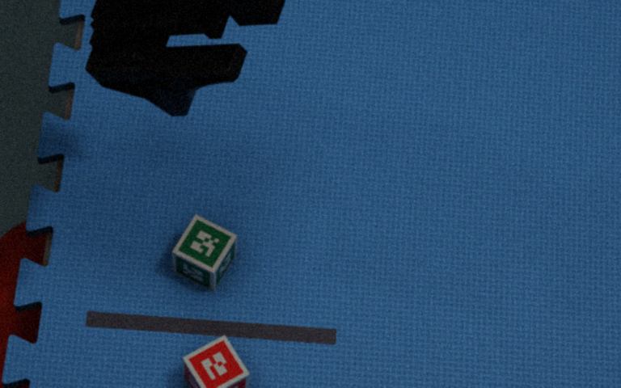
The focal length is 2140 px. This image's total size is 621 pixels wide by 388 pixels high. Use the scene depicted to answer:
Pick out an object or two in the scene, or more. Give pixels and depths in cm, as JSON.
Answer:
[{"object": "green cube", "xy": [199, 243], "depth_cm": 145.1}]

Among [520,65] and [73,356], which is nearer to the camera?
[73,356]

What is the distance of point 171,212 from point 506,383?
0.262 m

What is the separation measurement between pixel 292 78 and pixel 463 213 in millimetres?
161

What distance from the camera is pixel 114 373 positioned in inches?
56.71

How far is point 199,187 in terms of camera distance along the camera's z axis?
150.6 cm

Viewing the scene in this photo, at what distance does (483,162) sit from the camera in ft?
5.008

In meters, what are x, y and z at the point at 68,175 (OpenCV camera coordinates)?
(-0.171, -0.013, 1.505)

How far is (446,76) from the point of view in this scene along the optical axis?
1556 millimetres

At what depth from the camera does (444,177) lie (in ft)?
4.985

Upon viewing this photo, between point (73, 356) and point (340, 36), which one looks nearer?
point (73, 356)

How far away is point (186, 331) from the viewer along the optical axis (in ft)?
4.778

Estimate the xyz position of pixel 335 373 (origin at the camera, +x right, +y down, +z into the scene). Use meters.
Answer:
(0.017, 0.122, 1.448)

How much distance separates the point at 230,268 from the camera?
1479 millimetres

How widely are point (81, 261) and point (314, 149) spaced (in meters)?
0.185

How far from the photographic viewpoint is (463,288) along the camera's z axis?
1481mm

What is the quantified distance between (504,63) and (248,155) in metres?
0.203
